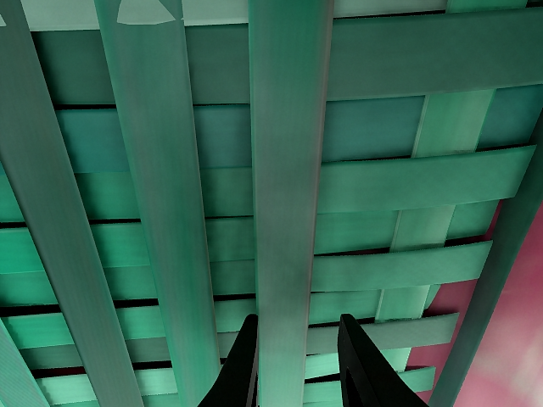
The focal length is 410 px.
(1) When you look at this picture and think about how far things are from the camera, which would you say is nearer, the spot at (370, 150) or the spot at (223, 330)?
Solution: The spot at (370, 150)
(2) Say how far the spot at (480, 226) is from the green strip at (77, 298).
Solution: 117 mm
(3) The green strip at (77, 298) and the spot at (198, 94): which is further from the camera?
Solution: The green strip at (77, 298)
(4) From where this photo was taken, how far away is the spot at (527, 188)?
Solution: 106 mm
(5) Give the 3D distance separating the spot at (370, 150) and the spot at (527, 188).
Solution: 45 mm
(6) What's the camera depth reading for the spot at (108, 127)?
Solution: 87 mm
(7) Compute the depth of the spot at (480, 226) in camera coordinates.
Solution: 118 mm
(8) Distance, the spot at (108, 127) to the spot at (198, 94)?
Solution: 22 mm
